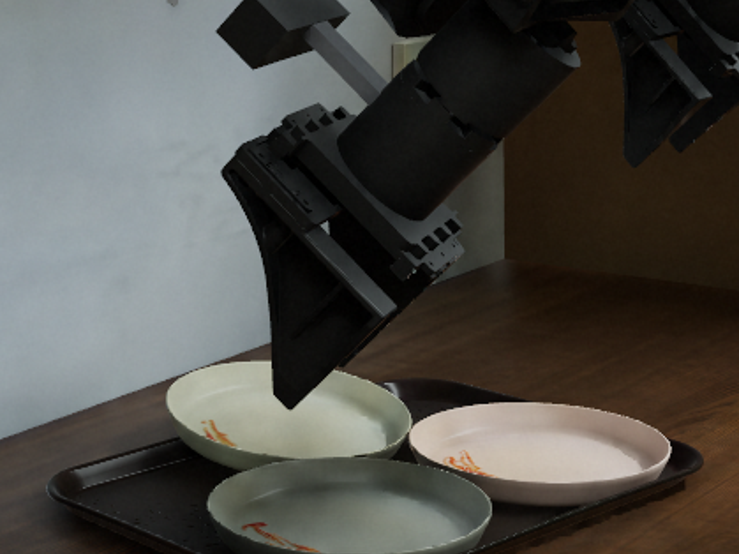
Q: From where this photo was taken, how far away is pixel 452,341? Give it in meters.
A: Looks like 1.69 m.
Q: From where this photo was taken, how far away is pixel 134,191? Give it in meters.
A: Looks like 1.49 m.
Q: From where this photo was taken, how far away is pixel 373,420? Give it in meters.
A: Looks like 1.41 m.
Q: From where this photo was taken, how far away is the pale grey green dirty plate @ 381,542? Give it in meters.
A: Looks like 1.17 m.
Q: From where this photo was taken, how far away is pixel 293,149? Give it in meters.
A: Looks like 0.82 m.
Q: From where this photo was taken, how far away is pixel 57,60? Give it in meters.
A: Looks like 1.39 m.
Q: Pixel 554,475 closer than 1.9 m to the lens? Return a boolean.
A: true
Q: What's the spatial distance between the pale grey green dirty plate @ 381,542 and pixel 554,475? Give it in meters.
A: The distance is about 0.18 m.
